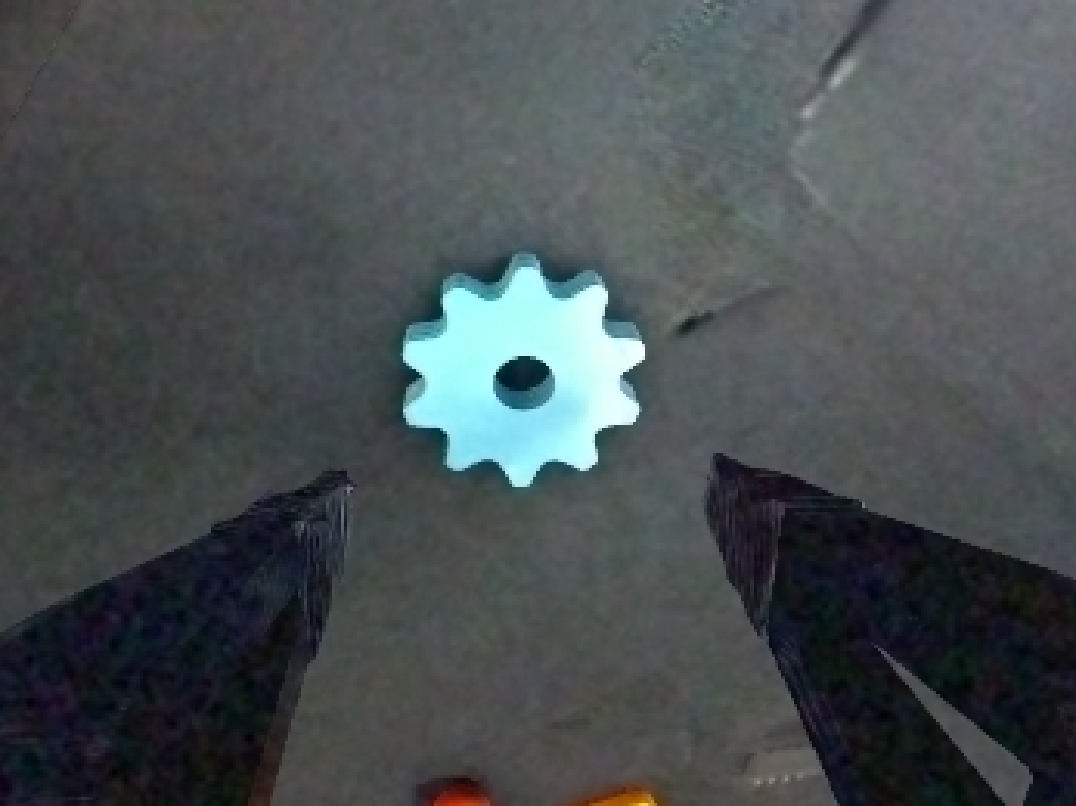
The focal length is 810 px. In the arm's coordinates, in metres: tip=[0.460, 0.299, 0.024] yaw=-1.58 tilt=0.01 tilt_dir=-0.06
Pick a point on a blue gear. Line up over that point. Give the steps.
Blue gear: at (482, 410)
Where the gripper would land: (518, 371)
Gap right in the image ≈ -0.008 m
Gap up in the image ≈ -0.005 m
Image right, in the arm's axes = (cos(yaw), sin(yaw)) = (cos(-1.58), sin(-1.58)) = (-0.009, -1.000)
Image up, in the arm's axes = (-sin(yaw), cos(yaw)) = (1.000, -0.009)
Move = gap right × image right + gap up × image up = -0.008 × (-0.009, -1.000) + (-0.005) × (1.000, -0.009) = (-0.005, 0.008) m
New position = tip + move = (0.460, 0.299) + (-0.005, 0.008) = (0.455, 0.307) m
Length of the move = √((-0.005)² + 0.008²) = 0.009 m
Already lined up (within 0.02 m)? 0.009 < 0.02, so yes
